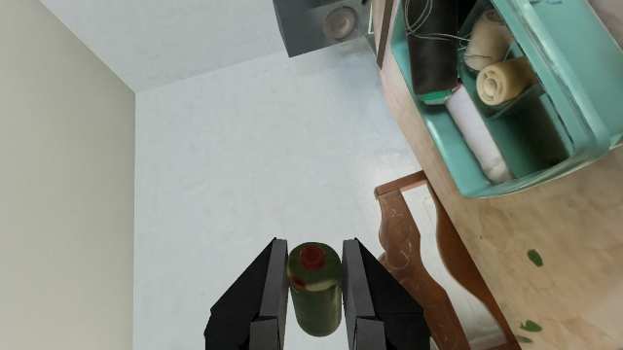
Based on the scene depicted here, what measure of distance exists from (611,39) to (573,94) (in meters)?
0.059

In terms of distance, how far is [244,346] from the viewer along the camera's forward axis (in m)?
0.078

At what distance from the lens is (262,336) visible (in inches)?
3.09

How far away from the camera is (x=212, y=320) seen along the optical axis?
0.084 metres

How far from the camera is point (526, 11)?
175 millimetres

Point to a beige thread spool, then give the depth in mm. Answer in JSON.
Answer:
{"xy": [486, 51], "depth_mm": 241}

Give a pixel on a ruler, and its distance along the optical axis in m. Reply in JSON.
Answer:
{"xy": [384, 38], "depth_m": 0.515}

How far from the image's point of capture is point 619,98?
165 millimetres

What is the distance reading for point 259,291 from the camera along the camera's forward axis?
93 millimetres

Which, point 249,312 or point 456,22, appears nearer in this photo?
point 249,312

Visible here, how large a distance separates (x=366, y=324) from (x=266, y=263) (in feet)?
0.141

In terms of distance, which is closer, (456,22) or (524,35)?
(524,35)

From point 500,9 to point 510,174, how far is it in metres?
0.154

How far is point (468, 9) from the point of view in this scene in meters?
0.256

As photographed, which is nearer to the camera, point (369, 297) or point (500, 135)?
point (369, 297)

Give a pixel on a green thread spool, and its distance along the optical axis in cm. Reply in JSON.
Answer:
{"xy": [312, 306], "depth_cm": 12.1}

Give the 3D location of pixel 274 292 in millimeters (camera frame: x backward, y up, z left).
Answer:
(-92, -41, 13)

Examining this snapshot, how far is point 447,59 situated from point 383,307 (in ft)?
0.853

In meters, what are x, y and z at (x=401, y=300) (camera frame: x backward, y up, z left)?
(-0.090, -0.043, -0.031)

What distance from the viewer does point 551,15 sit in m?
0.180
